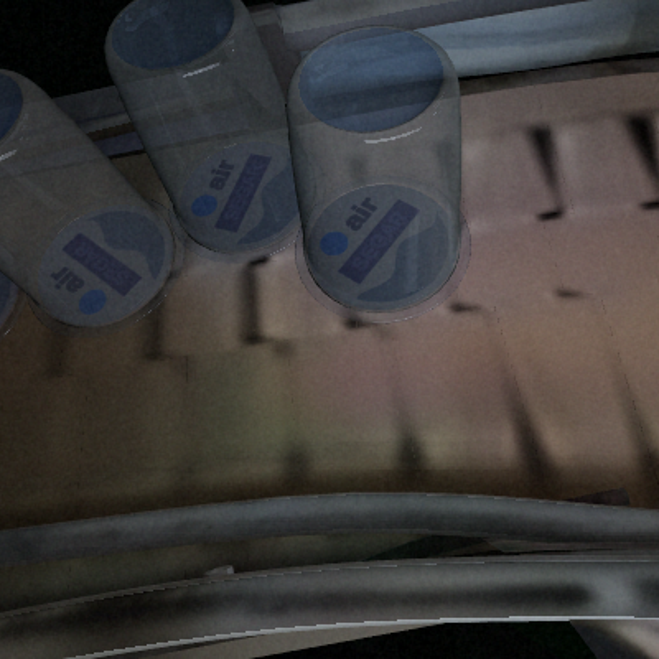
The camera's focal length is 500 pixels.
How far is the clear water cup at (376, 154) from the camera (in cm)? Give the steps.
True size ≈ 10.2 cm
Opposite edges: (368, 24), (388, 324)
Apparent size = √((388 - 368)² + (324 - 24)²) = 301 px
Depth = focal length · true size / apparent size = 500 · 10.2 / 301 = 16.9 cm
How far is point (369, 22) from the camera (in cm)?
20.7
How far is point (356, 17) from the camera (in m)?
0.206
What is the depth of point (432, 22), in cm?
21.1
